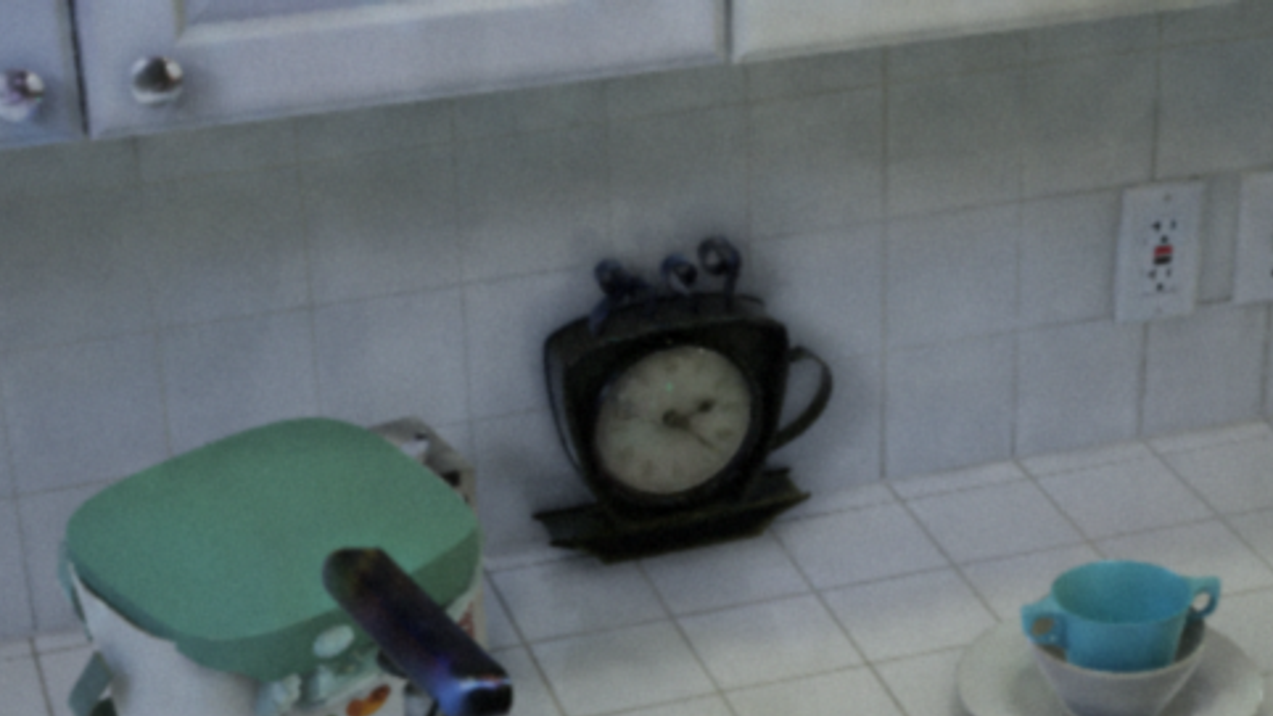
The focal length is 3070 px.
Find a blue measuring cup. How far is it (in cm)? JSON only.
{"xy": [1136, 614], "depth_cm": 213.4}
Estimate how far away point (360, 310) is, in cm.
221.1
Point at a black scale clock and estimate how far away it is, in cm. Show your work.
Location: (680, 429)
Edge pixels: (674, 552), (695, 269)
Size in pixels = sqrt((695 - 674)^2 + (552 - 269)^2) = 284 px
True size: about 22.3 cm
Depth = focal length * true size / size in pixels = 3070 * 22.3 / 284 = 241.1 cm
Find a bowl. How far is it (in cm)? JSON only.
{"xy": [1144, 693], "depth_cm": 206.3}
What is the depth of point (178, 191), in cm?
212.3
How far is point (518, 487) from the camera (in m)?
2.324
